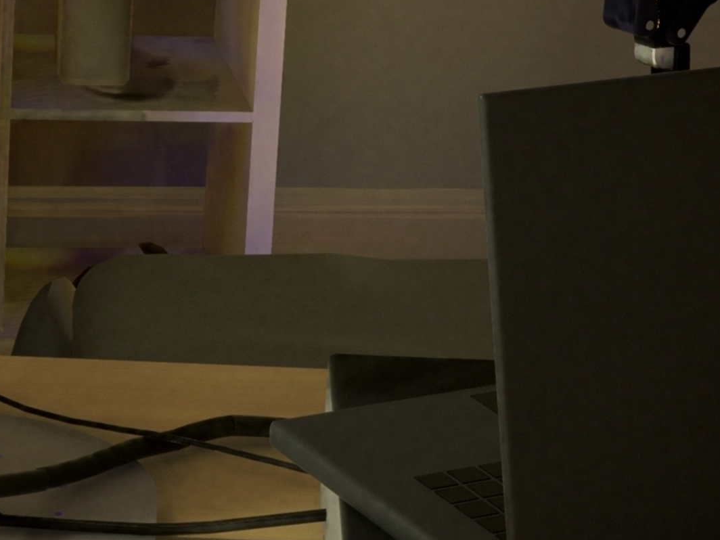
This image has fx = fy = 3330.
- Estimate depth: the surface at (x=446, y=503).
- 5.3 ft
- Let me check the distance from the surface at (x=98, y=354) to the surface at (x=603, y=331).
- 6.1 ft
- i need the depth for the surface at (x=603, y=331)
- 5.0 ft
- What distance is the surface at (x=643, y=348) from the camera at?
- 5.1 ft
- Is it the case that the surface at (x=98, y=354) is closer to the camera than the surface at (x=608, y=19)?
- no
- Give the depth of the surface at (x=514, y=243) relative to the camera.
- 4.9 ft
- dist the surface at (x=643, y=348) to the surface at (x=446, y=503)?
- 0.5 ft
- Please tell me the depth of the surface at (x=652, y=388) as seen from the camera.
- 5.1 ft
